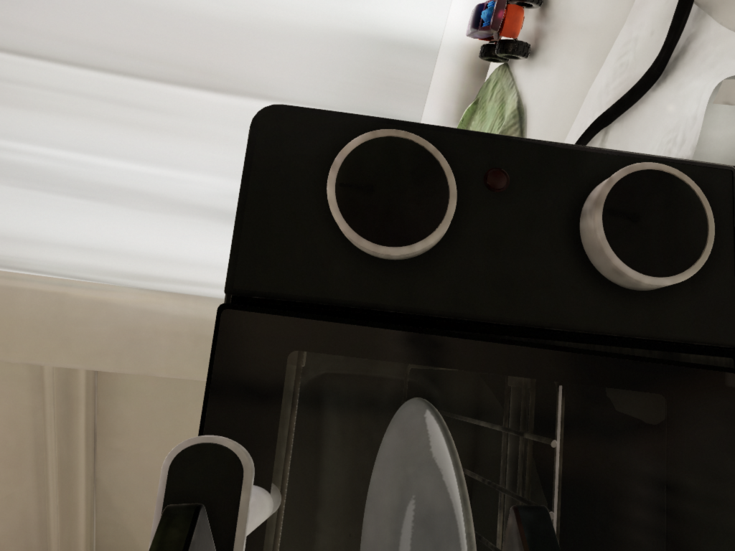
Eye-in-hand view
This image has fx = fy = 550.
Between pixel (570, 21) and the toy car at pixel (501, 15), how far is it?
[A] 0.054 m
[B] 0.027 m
[A] 0.054 m
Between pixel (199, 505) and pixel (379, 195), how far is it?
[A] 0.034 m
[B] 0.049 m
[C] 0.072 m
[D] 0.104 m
[D] 0.104 m
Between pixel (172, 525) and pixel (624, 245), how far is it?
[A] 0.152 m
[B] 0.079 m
[A] 0.152 m
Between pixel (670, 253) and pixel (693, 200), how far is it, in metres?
0.021 m.
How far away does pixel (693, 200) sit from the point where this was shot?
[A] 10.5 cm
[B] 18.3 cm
[B] 18.3 cm
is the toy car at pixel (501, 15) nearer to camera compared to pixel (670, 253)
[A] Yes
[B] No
[B] No
